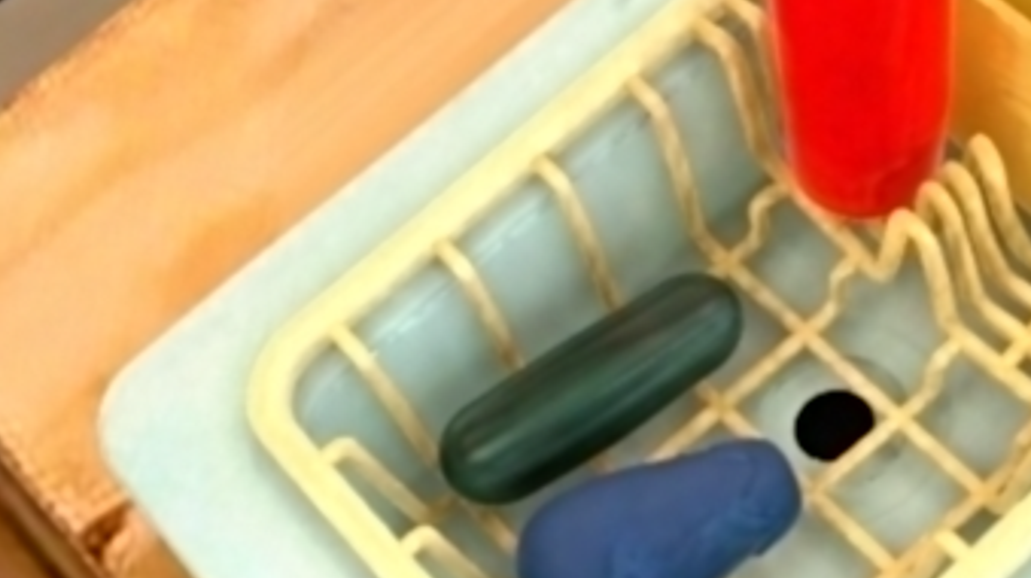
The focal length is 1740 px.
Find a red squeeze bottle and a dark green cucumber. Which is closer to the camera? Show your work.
Red squeeze bottle: at (843, 1), depth ≈ 29.8 cm
Dark green cucumber: at (624, 384), depth ≈ 35.2 cm
Compare the depths: 29.8 < 35.2
Closer to the camera: red squeeze bottle
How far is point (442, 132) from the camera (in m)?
0.35
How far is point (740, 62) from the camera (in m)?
0.35
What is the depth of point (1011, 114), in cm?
35.5
